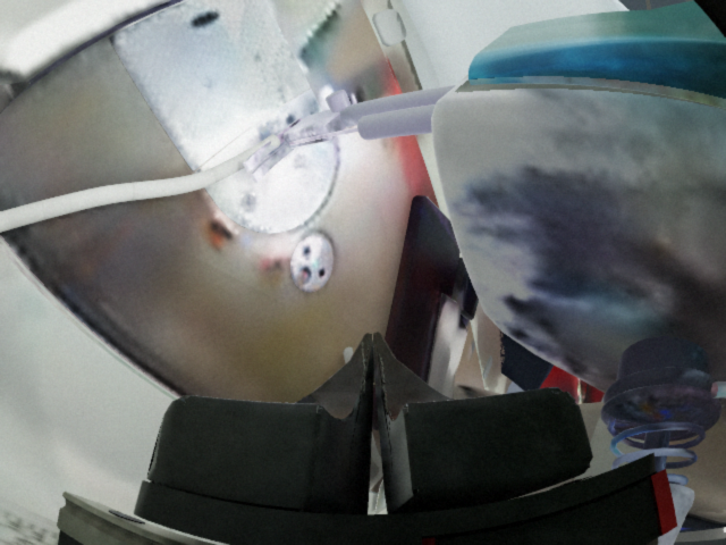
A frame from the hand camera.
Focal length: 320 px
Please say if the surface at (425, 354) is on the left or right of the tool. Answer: right
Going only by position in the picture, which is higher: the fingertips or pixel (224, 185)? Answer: pixel (224, 185)
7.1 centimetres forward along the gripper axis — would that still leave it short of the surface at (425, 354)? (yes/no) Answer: no
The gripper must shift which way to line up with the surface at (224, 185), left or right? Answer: left
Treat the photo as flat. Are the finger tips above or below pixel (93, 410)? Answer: above
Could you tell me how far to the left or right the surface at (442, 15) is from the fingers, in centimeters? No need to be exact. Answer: right 4
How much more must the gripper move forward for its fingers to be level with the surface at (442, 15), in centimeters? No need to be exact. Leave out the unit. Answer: 12
